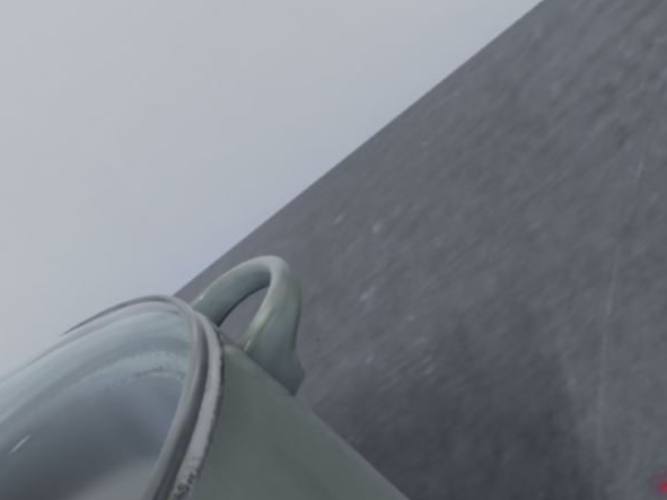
From the viewpoint of this photo, the surface at x=135, y=209 is 31.3 in away.
From the viewpoint of this photo, the surface at x=607, y=254 is 15.5 in away.
From the viewpoint of this photo, the surface at x=31, y=115 is 29.8 in away.
From the viewpoint of this photo, the surface at x=292, y=189 is 31.3 in away.
From the viewpoint of this photo, the surface at x=569, y=3 is 26.7 in away.
From the viewpoint of this photo, the surface at x=191, y=358 is 8.2 in away.
